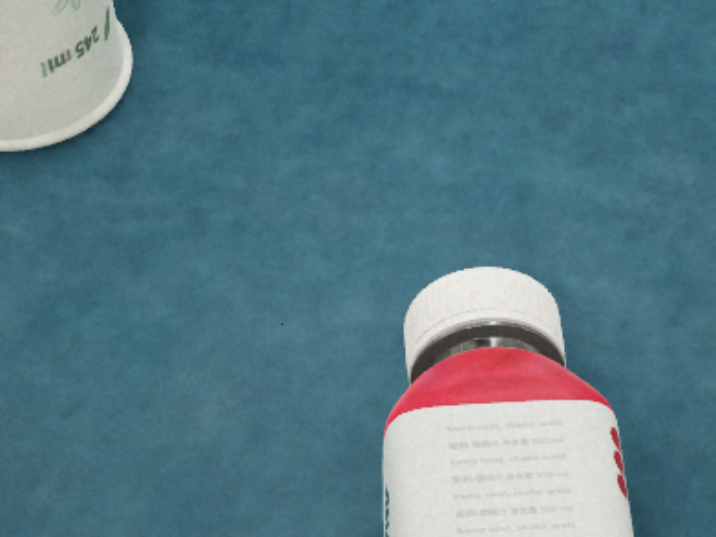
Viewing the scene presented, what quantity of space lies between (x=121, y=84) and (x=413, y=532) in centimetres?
23.1

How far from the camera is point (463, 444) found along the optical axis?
1.037 meters

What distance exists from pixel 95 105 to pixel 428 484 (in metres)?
0.214

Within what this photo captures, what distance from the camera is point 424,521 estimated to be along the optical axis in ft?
3.350

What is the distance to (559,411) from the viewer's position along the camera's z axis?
3.426 feet

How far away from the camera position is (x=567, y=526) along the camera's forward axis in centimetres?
101.8

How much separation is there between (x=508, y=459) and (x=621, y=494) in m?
0.028

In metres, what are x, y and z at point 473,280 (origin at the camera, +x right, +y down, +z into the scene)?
(0.029, 0.003, 1.089)

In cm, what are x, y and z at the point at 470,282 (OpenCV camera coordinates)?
(2.8, 0.3, 108.8)

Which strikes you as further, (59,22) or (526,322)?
(59,22)

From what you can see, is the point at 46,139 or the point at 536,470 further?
the point at 46,139

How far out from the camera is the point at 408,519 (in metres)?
1.024

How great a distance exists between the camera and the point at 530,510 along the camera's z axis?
1022 millimetres

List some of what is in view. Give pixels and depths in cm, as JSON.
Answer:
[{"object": "red bottle", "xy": [532, 483], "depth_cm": 102.8}]

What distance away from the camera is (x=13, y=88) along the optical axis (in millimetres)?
1177

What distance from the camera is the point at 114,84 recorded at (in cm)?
120.4
